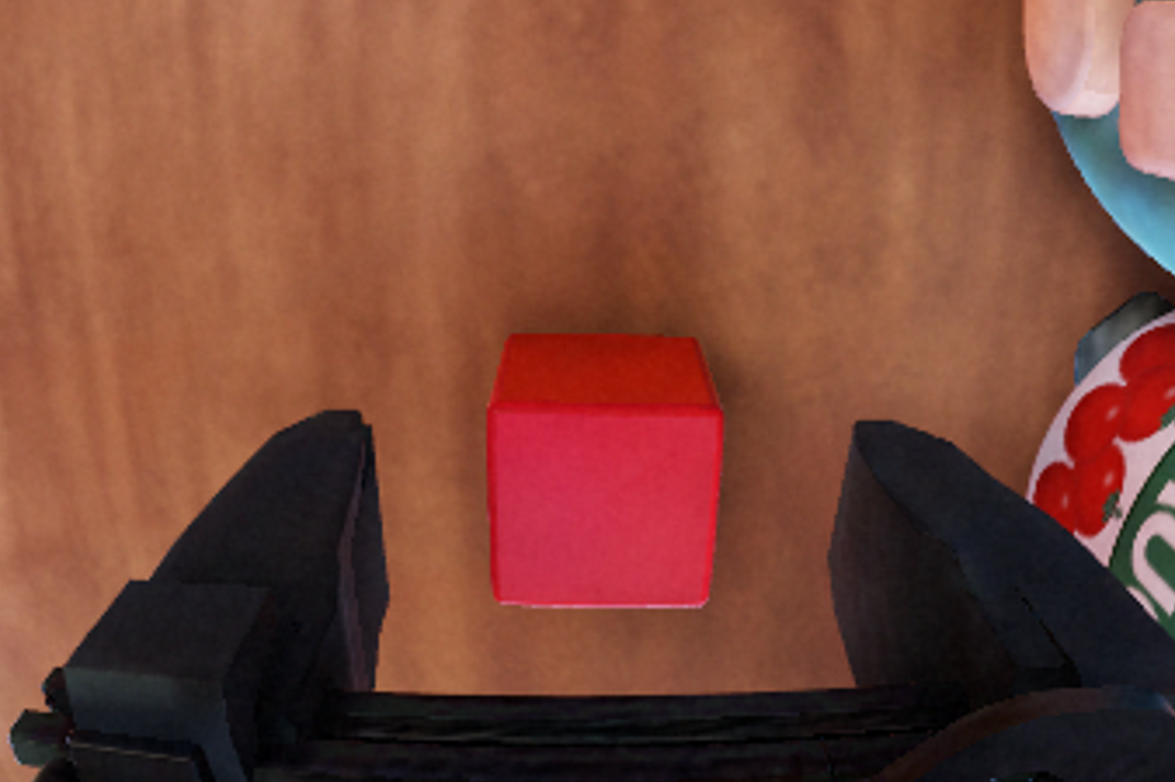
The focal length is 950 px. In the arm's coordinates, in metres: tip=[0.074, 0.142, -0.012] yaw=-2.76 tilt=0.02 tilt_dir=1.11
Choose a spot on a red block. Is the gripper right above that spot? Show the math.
Red block: at (582, 498)
Spot straight below the gripper: (610, 492)
Error right in the image ≈ -0.004 m
Error up in the image ≈ -0.001 m
Image right, in the arm's axes = (cos(yaw), sin(yaw)) = (cos(-2.76), sin(-2.76)) = (-0.928, -0.372)
Image up, in the arm's axes = (-sin(yaw), cos(yaw)) = (0.372, -0.928)
Move = error right × image right + error up × image up = -0.004 × (-0.928, -0.372) + (-0.001) × (0.372, -0.928) = (0.003, 0.002) m
Goal = tip + move = (0.074, 0.142) + (0.003, 0.002) = (0.077, 0.144) m
Distance to move = √(0.003² + 0.002²) = 0.004 m
Lined up (within 0.02 m)? 0.004 < 0.02, so yes
